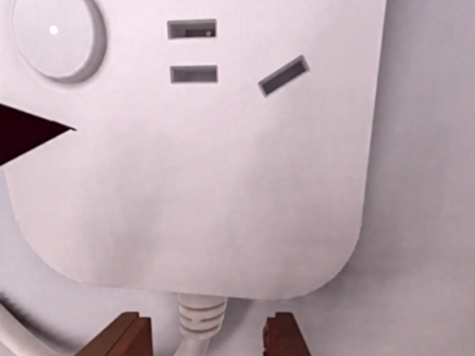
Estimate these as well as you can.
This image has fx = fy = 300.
Q: From the jaws, how far left or right is the point at (x=375, y=206) (mm)?
A: That's 44 mm right.
Q: How far forward is the point at (x=375, y=206), measured from the fingertips along where the gripper points (mm)?
A: That'd be 12 mm.
Q: Robot, is the point at (x=389, y=4) under 170 mm from your finger tips?
A: Yes.
